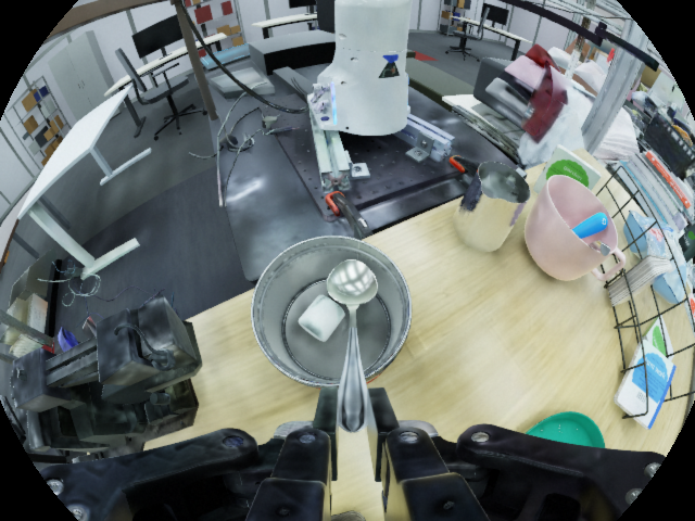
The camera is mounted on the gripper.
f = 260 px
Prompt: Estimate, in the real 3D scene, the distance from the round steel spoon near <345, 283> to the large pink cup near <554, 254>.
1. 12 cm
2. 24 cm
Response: 2

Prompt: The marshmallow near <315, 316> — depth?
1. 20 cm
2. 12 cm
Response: 1

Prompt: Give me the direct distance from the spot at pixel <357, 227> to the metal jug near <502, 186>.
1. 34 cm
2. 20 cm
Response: 2

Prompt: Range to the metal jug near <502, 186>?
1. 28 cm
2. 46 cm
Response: 1

